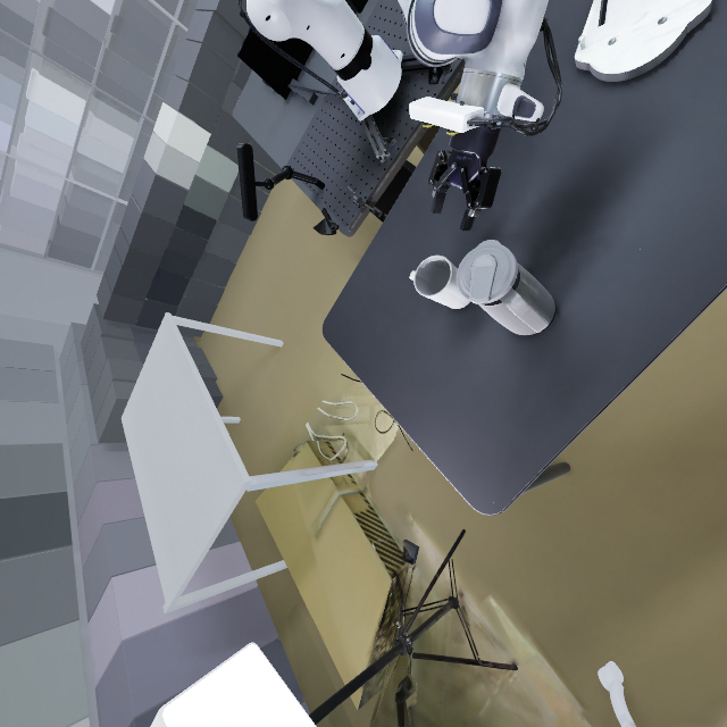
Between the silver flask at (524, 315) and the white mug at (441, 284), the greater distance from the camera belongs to the white mug.
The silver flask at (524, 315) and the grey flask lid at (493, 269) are 0.080 meters apart.
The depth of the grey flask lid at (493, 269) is 0.493 meters.
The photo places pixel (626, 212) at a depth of 0.603 meters.
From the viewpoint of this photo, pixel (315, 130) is 1.219 meters away.
